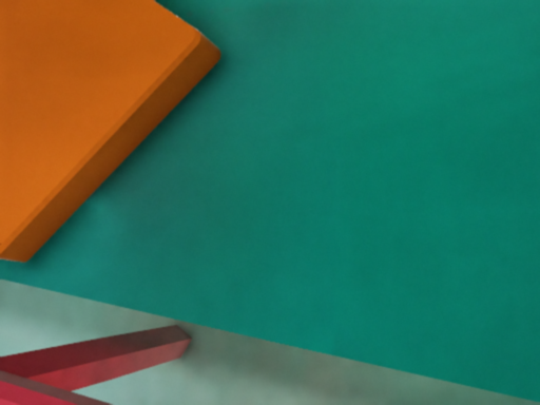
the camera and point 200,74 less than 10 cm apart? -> No
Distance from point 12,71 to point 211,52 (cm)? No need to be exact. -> 6 cm
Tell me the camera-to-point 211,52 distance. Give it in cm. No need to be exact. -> 18 cm
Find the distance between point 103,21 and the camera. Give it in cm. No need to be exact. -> 19 cm
